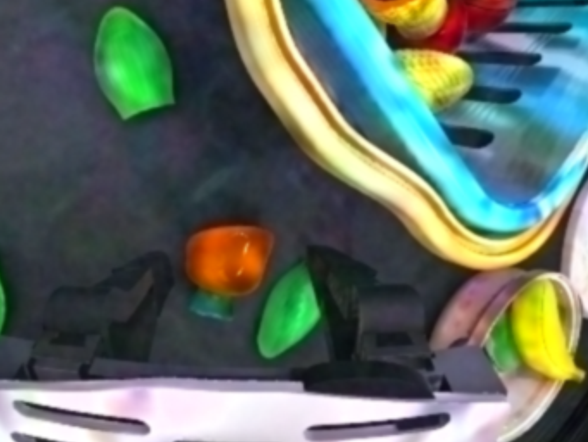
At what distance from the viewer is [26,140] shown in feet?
0.622

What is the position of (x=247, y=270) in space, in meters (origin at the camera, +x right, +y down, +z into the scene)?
(-0.020, 0.022, 0.205)

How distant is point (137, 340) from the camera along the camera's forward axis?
0.168m

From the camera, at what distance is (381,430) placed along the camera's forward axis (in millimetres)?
112

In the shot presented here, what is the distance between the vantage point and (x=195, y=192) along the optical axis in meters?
0.226

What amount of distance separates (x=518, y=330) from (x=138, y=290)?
24.4 cm

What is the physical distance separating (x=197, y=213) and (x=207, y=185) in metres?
0.015

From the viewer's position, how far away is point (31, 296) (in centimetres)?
20.2

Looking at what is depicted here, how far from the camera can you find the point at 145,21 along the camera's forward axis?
0.660ft

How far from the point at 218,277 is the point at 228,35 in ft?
0.391

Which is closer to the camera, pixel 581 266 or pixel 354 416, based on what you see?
pixel 354 416

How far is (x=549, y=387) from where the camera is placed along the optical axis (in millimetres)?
297

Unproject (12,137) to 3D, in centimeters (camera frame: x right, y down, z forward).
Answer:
(-13.1, -3.5, 18.6)

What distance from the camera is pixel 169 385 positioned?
0.100 meters

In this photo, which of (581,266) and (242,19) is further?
(581,266)

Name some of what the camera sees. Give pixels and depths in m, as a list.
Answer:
- orange toy food [231,263]: 0.202 m
- teal basket [333,95]: 0.129 m
